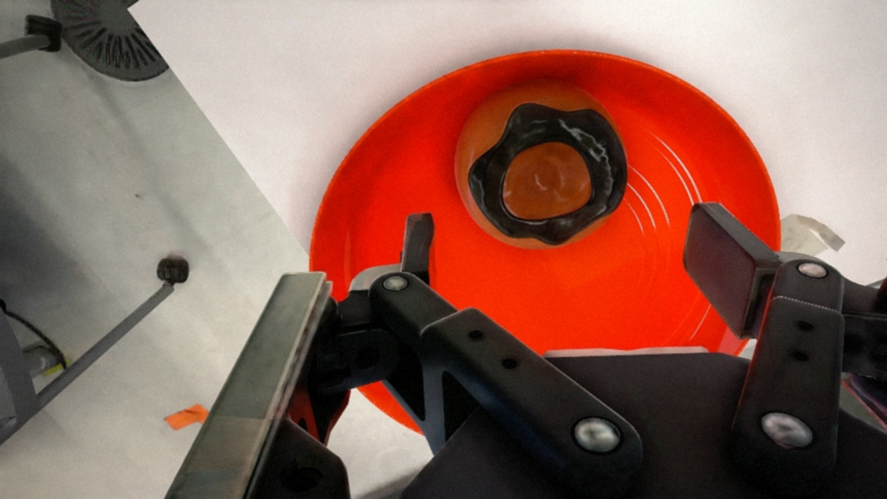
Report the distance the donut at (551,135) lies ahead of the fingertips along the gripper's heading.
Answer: 2.0 centimeters in the pointing direction.
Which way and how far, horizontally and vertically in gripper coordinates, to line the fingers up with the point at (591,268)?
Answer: It's 2.7 centimeters right and 4.1 centimeters down.
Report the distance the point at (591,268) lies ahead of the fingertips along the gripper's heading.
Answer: 4.4 centimeters in the pointing direction.
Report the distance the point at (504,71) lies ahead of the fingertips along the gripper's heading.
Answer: 3.7 centimeters in the pointing direction.
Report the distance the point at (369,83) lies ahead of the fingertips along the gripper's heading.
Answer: 4.9 centimeters in the pointing direction.
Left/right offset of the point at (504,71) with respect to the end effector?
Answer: Something like 1.4 centimeters left.
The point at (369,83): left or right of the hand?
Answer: Easy: left.
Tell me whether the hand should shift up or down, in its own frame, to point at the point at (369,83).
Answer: The gripper should go up.
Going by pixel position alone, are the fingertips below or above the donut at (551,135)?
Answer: In the picture, the fingertips are below the donut at (551,135).
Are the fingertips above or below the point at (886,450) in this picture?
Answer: The fingertips appear above the point at (886,450) in the picture.
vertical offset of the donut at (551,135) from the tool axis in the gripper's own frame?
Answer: You'd move 2.3 centimeters up.
